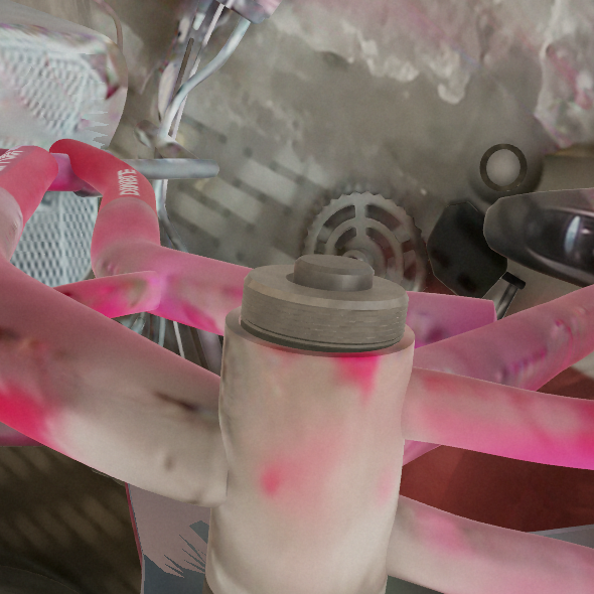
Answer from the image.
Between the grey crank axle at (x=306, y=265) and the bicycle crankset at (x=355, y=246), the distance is 667 mm.
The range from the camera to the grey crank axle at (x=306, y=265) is 160 mm.
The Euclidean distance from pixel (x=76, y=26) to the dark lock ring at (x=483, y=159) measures 394 mm.
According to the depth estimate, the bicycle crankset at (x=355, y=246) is 822 mm from the camera.
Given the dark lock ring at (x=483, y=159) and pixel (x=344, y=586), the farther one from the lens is the dark lock ring at (x=483, y=159).
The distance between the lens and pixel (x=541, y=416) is 158 mm.
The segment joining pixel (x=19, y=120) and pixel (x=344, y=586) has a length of 598 mm.
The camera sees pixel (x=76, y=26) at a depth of 740 mm.
